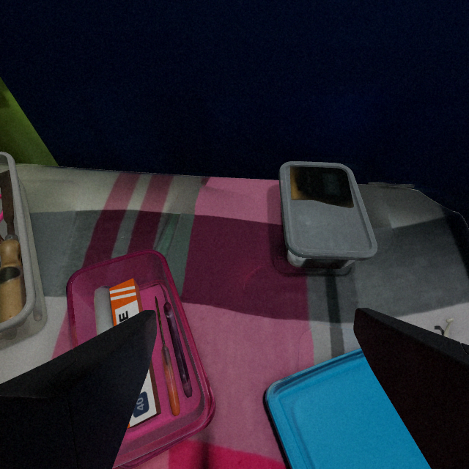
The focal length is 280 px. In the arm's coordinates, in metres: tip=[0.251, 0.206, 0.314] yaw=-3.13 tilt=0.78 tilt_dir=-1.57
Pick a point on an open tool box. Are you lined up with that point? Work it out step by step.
Open tool box: pixel (33, 309)
Spot straight below the gripper: (231, 380)
Offset right in the image ≈ -0.221 m
Offset up in the image ≈ 0.072 m
Image right, in the arm's axes = (cos(yaw), sin(yaw)) = (cos(-3.13), sin(-3.13)) = (-1.000, -0.012)
Image up, in the arm's axes = (-sin(yaw), cos(yaw)) = (0.012, -1.000)
Move = offset right × image right + offset up × image up = -0.221 × (-1.000, -0.012) + 0.072 × (0.012, -1.000) = (0.222, -0.069) m
Goal = tip + move = (0.251, 0.206) + (0.222, -0.069) = (0.473, 0.137) m
Distance to move = √(0.222² + (-0.069)²) = 0.232 m
Lined up (within 0.02 m)? 0.232 ≥ 0.02, so no
